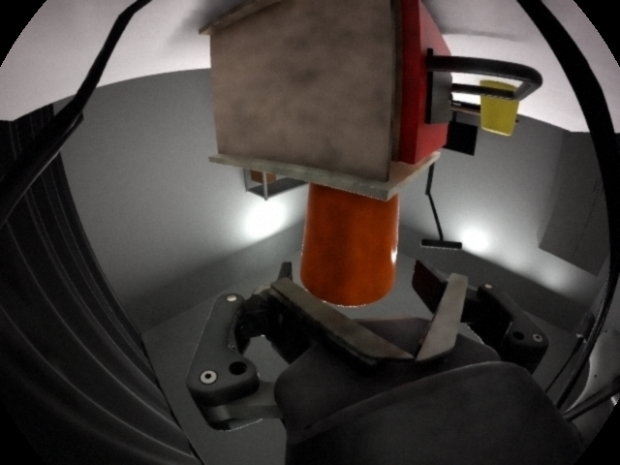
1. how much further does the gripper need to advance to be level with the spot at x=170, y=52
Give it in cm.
about 5.9 cm
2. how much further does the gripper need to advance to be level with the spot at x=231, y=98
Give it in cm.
about 2.0 cm
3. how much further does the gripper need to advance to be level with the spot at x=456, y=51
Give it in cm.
about 6.2 cm
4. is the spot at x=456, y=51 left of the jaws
nope
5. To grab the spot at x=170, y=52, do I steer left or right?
left
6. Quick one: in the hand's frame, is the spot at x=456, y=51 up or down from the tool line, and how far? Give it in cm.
20.3 cm up
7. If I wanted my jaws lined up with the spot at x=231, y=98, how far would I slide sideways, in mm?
89 mm left
